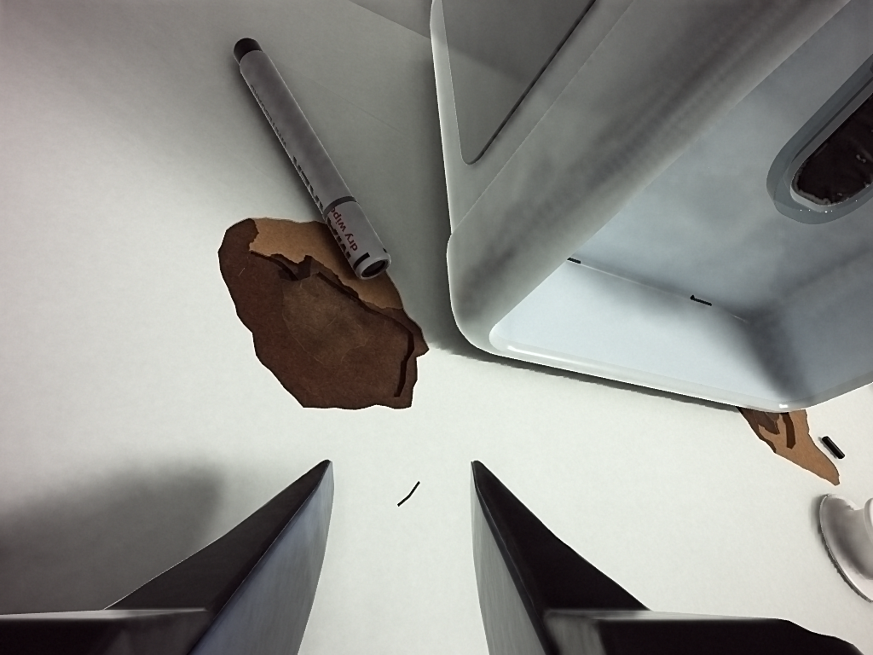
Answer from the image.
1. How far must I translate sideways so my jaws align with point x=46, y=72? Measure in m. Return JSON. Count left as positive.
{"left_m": 0.145}
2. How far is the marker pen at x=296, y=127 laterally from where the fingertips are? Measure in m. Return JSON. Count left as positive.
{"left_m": 0.054}
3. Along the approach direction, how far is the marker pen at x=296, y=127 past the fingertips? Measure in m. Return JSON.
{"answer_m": 0.147}
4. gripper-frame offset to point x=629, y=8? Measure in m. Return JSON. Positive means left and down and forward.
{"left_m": -0.064, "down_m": -0.113, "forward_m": 0.067}
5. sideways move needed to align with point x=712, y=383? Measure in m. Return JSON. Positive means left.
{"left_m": -0.153}
